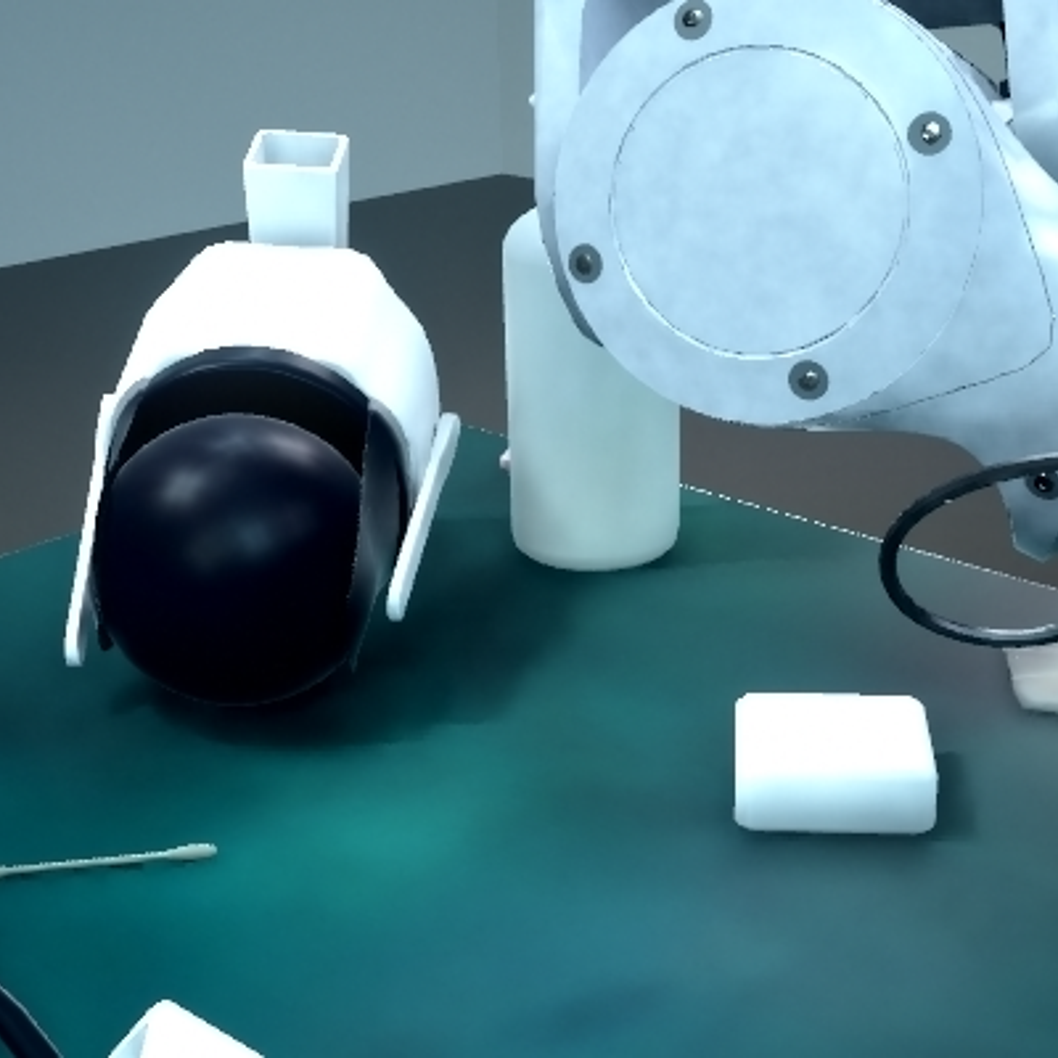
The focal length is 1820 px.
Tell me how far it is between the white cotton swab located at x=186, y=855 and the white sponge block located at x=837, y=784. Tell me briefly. It comes to 186 millimetres.
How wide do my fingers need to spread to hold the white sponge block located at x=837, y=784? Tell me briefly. Close to 57 millimetres.
